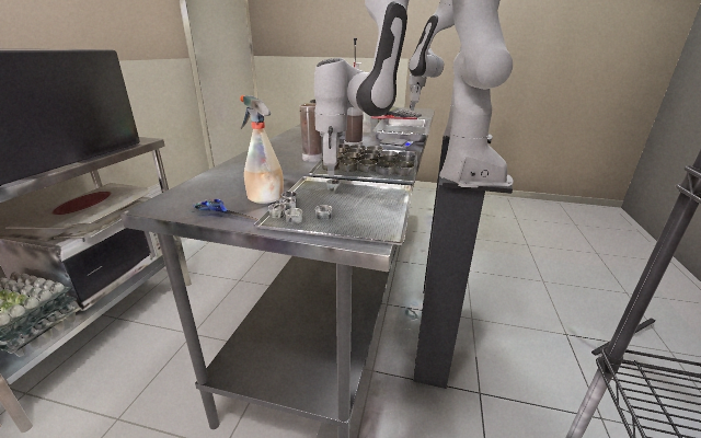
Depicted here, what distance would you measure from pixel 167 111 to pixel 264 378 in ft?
6.759

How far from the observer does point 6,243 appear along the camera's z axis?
1443 millimetres

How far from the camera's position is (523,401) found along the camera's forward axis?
1.419m

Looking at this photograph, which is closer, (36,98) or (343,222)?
(343,222)

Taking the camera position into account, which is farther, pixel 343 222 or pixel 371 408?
pixel 371 408

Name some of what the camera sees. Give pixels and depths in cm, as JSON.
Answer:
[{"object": "wire rack", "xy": [610, 355], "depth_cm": 63.9}, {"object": "perforated tray", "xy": [355, 208], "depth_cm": 91.4}, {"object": "spray bottle", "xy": [267, 171], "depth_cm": 90.7}]

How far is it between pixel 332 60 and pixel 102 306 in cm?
150.2

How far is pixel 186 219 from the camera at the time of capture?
853 mm

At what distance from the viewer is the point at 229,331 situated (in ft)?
5.744

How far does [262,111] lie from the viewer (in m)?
0.851

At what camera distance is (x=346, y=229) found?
31.86 inches

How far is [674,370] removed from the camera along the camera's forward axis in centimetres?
61.6

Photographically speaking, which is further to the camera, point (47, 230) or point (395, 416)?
point (47, 230)

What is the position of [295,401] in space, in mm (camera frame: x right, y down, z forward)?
(-182, 600, 1136)

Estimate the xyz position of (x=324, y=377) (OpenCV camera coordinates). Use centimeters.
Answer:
(-9.1, 55.9, 122.0)

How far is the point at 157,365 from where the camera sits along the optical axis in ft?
5.120

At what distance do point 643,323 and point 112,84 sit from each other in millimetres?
2784

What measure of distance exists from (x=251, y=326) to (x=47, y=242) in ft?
2.946
